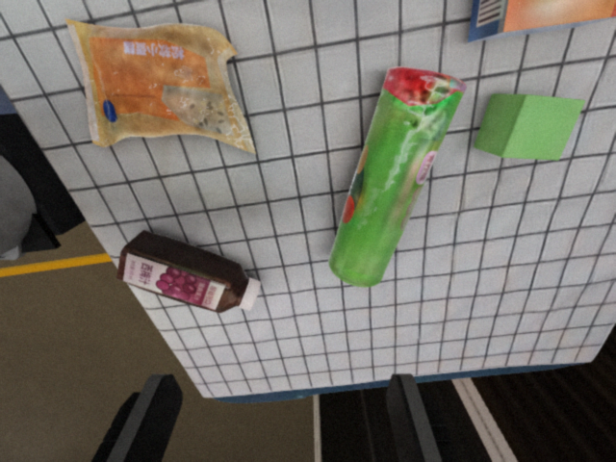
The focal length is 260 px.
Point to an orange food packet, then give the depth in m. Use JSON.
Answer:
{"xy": [128, 88], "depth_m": 0.229}

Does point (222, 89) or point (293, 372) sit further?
point (293, 372)

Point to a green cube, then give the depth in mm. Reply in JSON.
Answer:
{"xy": [517, 136], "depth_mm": 231}

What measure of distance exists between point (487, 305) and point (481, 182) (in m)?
0.203

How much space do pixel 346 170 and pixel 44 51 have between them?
0.305m

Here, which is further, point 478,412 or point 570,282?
point 478,412

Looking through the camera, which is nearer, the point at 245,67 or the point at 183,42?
the point at 183,42

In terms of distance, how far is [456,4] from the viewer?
8.94 inches

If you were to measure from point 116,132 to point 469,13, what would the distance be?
341 millimetres

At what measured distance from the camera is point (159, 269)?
292 mm

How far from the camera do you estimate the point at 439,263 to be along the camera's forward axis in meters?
0.356

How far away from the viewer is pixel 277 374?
0.469 meters

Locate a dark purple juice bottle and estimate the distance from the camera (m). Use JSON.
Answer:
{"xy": [215, 275], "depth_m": 0.307}

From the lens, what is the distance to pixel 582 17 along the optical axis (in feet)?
0.626

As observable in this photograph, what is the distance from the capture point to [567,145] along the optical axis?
0.284 meters

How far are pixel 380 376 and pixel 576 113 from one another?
451 millimetres

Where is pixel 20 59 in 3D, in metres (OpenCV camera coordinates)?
(-0.267, -0.159, 0.244)

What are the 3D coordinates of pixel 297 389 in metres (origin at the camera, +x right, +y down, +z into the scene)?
(-0.019, 0.295, 0.490)

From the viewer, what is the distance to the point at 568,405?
1.974ft

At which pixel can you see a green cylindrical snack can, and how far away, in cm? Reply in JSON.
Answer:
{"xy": [390, 154], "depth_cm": 22.5}

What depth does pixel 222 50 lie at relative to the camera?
23.7cm
